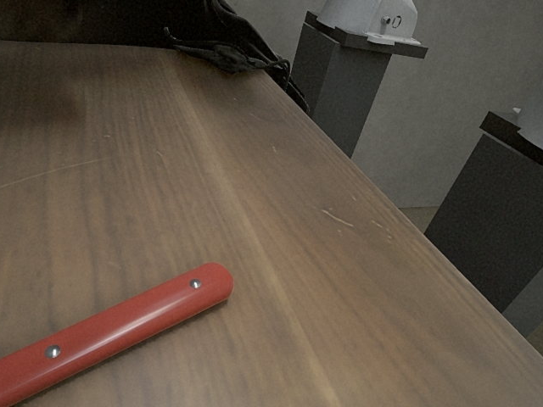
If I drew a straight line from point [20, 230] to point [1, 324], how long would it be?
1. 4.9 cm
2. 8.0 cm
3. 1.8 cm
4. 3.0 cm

1.

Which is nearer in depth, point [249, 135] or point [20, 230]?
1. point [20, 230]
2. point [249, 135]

1.

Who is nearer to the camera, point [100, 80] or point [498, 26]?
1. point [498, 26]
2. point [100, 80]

2.

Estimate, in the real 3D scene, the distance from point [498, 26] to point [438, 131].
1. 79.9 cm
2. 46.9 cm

2.

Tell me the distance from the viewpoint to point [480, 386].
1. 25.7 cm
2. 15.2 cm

2.

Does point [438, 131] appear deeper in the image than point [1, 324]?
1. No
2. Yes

2.

